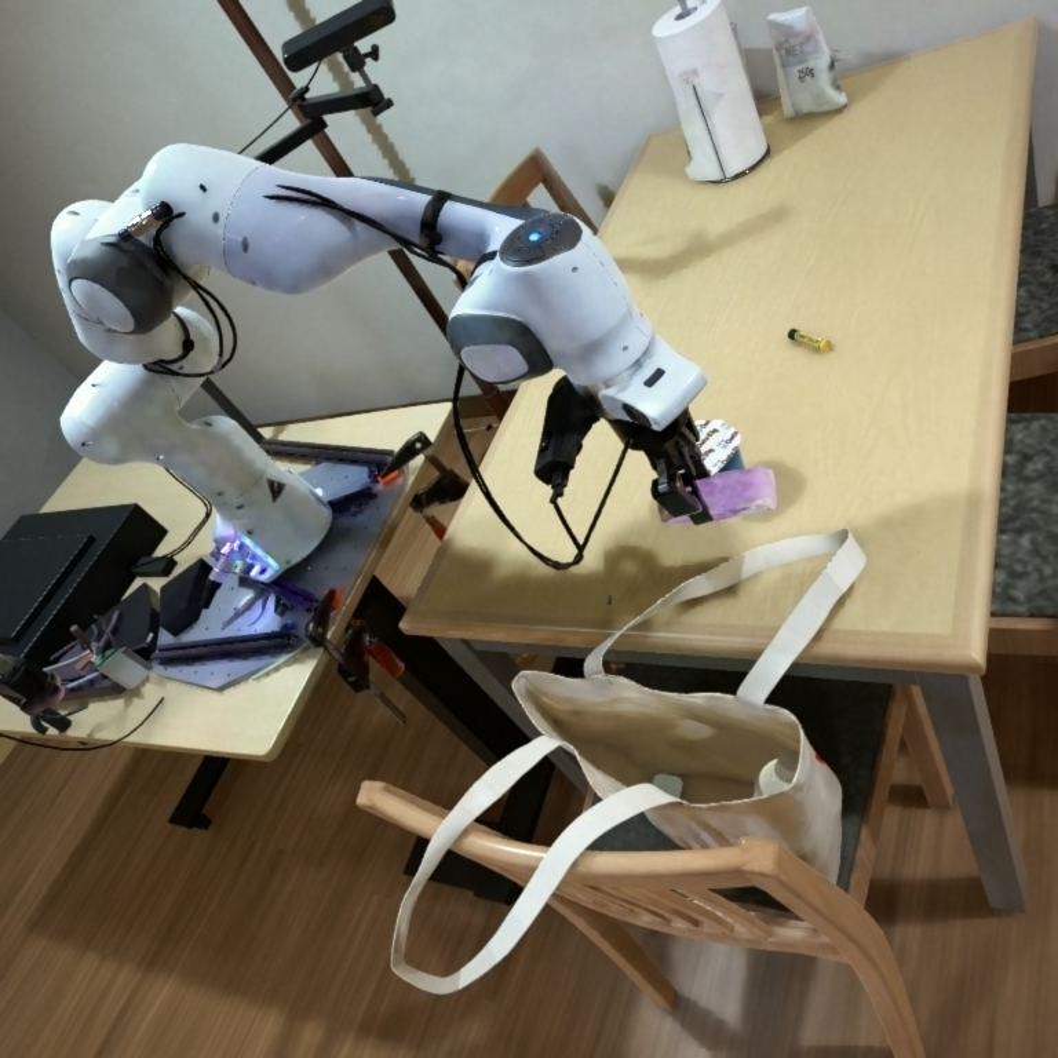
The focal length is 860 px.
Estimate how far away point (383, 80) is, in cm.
206.0
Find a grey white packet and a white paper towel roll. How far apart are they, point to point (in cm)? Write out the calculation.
Grey white packet: pixel (810, 83), depth ≈ 158.5 cm
White paper towel roll: pixel (714, 61), depth ≈ 147.3 cm
Gap across the image ≈ 20.3 cm
Depth gap = 158.5 - 147.3 = 11.2 cm
Straight-line distance = sqrt(gap across the image^2 + depth gap^2) = sqrt(20.3^2 + 11.2^2) = 23.2 cm
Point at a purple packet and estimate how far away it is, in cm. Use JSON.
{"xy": [726, 499], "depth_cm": 89.6}
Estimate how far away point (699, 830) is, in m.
1.004
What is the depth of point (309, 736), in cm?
233.5
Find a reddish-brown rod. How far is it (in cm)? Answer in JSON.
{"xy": [259, 44], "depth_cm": 185.5}
